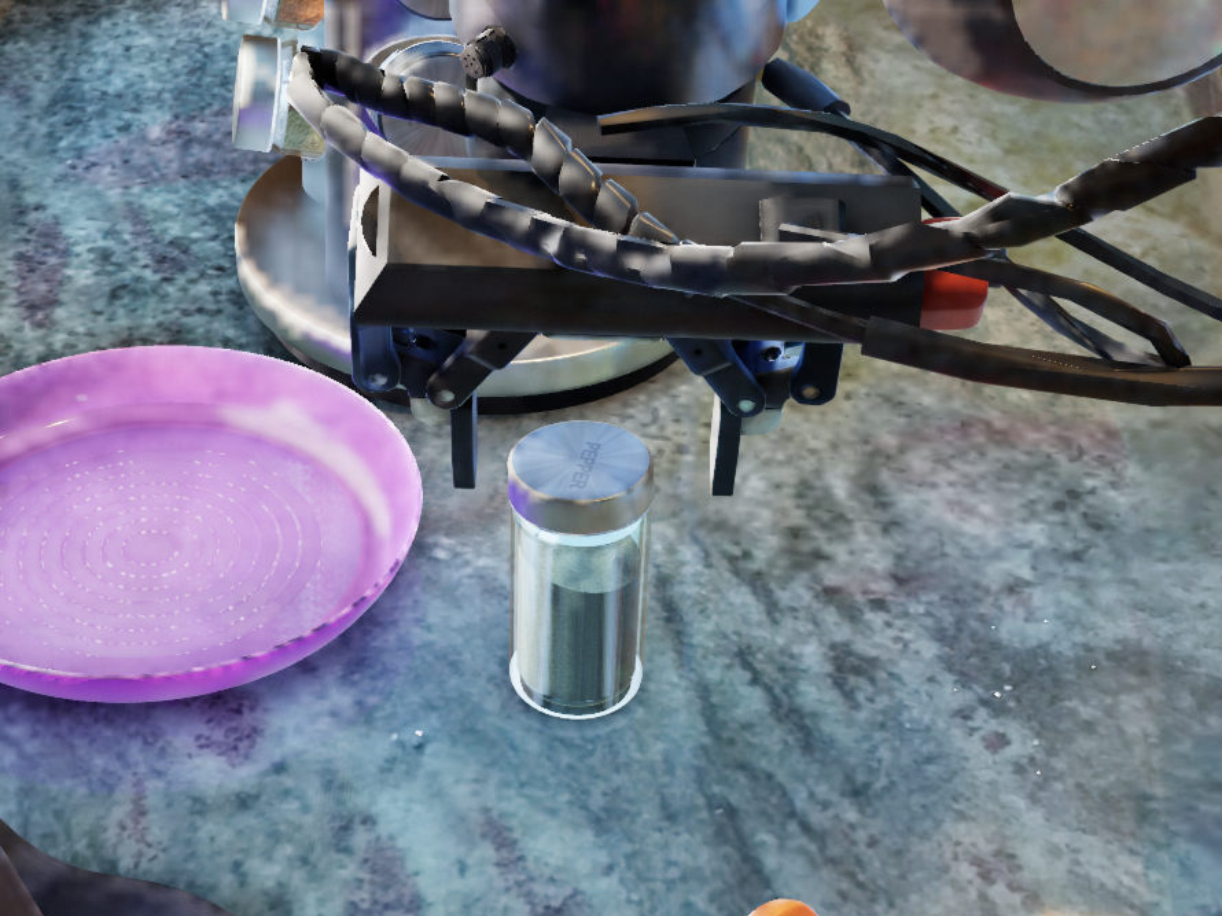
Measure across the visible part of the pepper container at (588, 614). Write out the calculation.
Physical size ≈ 4.3 cm
Edge pixels: (509, 611), (646, 613)
Size in pixels = √((646 - 509)² + (613 - 611)²) = 137 px
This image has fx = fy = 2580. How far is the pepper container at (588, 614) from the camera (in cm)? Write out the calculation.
Depth = focal length × physical size / size in pixels = 2580 × 4.3 / 137 = 81.0 cm
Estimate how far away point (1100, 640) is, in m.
0.88
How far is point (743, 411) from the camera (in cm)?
75.2
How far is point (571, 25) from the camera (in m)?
0.61
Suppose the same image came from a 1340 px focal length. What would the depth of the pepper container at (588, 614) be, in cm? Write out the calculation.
Depth = focal length × physical size / size in pixels = 1340 × 4.3 / 137 = 42.1 cm
